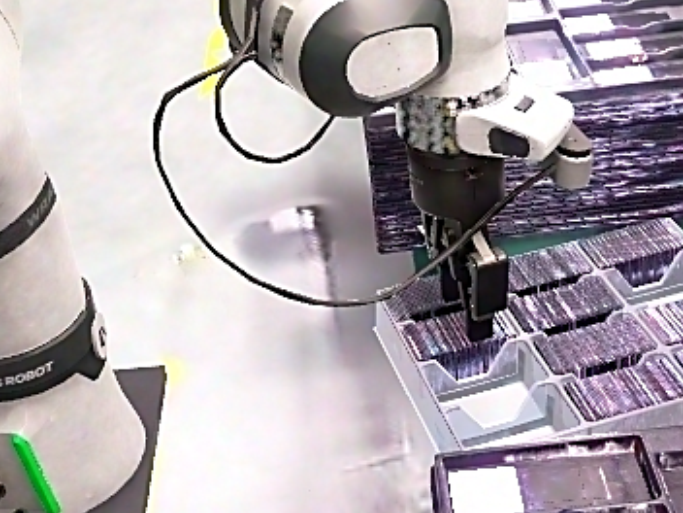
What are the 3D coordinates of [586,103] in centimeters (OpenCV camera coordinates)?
(23.4, -14.6, 114.4)

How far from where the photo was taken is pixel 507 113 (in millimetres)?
870

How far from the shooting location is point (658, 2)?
1.299m

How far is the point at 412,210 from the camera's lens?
1200 mm

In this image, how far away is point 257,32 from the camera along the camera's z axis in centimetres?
84.7

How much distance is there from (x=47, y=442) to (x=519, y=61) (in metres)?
0.646

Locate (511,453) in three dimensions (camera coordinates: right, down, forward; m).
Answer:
(0.122, 0.141, 0.863)

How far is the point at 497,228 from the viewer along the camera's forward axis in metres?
1.215

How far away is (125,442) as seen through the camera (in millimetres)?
891

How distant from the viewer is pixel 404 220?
3.957 ft

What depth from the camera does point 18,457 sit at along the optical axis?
32.63 inches

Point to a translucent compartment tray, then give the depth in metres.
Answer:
(507, 401), 1.019 metres
